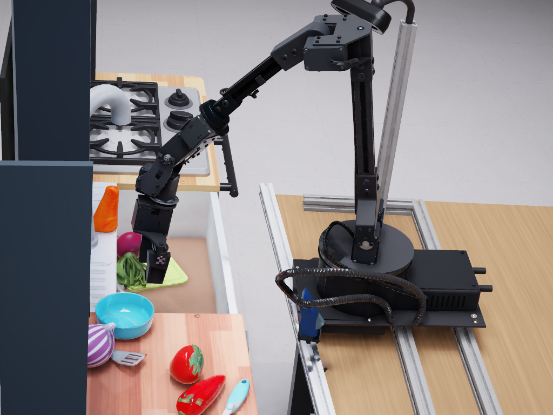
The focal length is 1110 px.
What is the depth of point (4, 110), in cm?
124.2
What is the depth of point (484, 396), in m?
1.356
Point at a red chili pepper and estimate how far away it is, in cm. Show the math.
Position in the image: (190, 400)
Edge pixels: (192, 385), (210, 403)
Size in pixels = √((210 − 192)² + (403 − 385)²) = 25 px
Real size ≈ 2.9 cm
Distance = focal length × real size ÷ size in pixels = 1110 × 2.9 ÷ 25 = 128.8 cm
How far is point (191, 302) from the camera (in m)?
1.621
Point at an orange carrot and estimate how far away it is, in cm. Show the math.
Position in the image: (110, 221)
Edge pixels: (105, 232), (107, 186)
Size in pixels = √((107 − 105)² + (232 − 186)²) = 46 px
Real size ≈ 6.8 cm
Distance = focal length × real size ÷ size in pixels = 1110 × 6.8 ÷ 46 = 164.1 cm
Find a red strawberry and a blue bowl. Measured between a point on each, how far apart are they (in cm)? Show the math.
Red strawberry: pixel (186, 367), depth ≈ 129.5 cm
Blue bowl: pixel (129, 313), depth ≈ 142.0 cm
Difference in the image plane ≈ 9.8 cm
Depth difference = 142.0 − 129.5 = 12.5 cm
Straight-line distance = √(difference in the image plane² + depth difference²) = √(9.8² + 12.5²) = 15.9 cm
